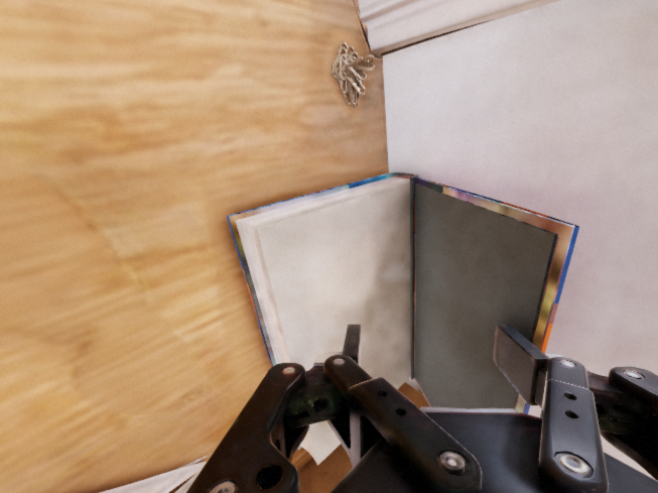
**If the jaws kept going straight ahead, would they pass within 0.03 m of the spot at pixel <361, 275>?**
Nope

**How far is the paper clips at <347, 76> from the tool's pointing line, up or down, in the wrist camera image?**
Up: 0.162 m

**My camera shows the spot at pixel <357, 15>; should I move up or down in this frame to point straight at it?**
Up

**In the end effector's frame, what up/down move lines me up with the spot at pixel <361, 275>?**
Up: 0.016 m

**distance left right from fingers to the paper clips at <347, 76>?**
Left: 0.049 m

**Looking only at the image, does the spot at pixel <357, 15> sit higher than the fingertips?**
Yep

